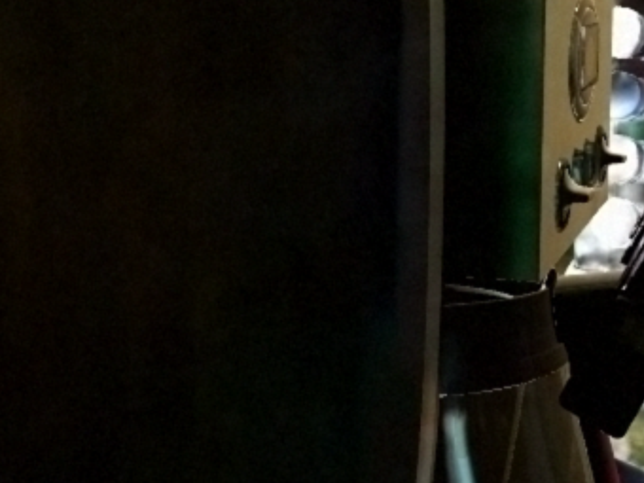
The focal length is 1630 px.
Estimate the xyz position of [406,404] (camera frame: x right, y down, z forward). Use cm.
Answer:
(2.1, 4.1, 41.8)

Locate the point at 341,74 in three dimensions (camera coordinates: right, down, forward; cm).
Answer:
(0.5, -4.2, 40.8)

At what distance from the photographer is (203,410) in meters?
0.434

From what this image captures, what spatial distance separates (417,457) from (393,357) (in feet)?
0.087

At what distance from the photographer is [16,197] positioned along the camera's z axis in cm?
44.0

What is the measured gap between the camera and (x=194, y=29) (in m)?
0.417

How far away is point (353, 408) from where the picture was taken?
42.2 cm

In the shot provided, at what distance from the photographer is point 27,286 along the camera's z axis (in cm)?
44.3

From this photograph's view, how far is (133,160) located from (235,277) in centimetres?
4.1

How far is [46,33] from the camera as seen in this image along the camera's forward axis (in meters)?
0.429

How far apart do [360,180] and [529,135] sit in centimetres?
4.5

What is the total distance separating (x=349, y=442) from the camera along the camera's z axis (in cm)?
42.4

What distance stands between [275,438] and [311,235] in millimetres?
55

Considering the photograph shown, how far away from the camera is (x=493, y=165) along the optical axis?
1.379 feet

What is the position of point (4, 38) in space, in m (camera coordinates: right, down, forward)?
(-0.084, -0.054, 0.433)

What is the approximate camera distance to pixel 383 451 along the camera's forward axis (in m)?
0.421
